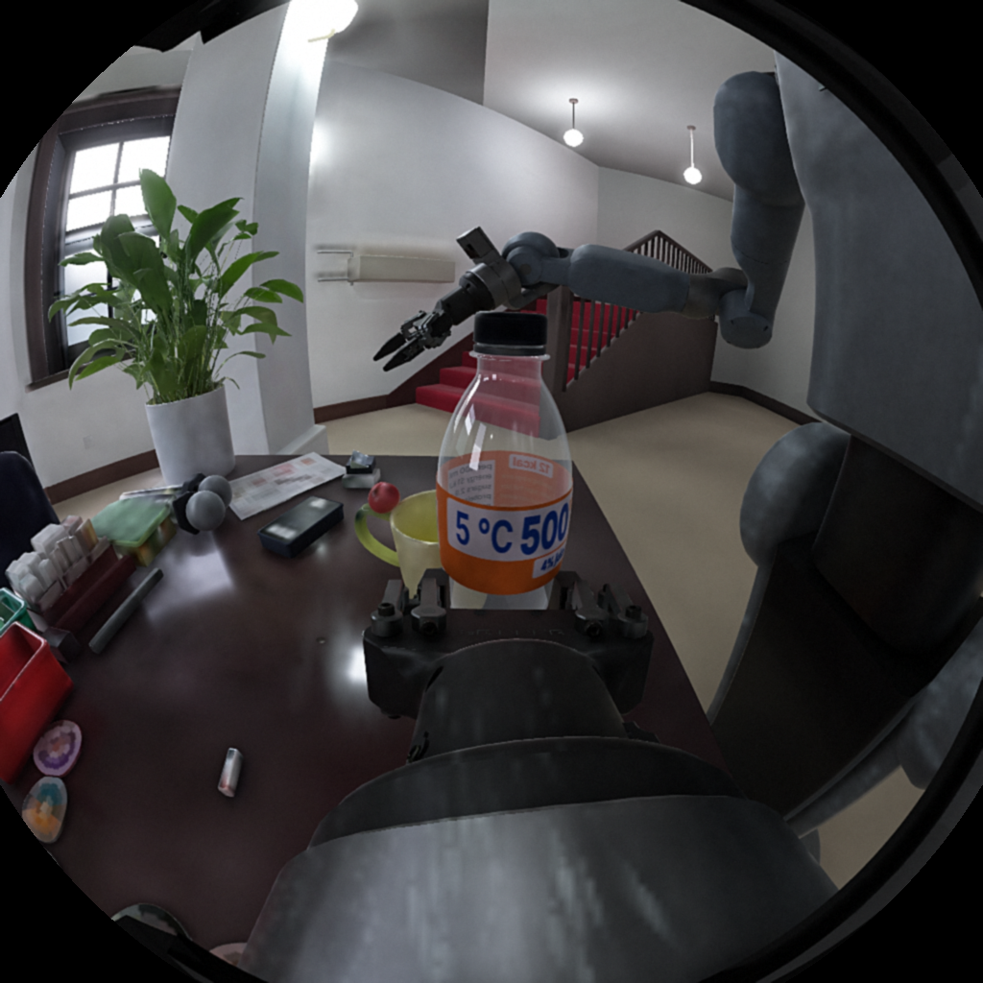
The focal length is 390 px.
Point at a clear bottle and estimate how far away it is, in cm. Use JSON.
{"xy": [521, 471], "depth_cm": 15.1}
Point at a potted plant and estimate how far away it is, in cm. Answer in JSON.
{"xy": [203, 442], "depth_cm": 53.9}
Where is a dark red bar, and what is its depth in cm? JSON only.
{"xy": [88, 599], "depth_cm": 26.6}
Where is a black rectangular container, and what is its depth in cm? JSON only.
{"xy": [327, 515], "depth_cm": 46.4}
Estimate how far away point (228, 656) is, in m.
0.277
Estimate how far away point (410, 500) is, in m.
0.361
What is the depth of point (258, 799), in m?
0.172
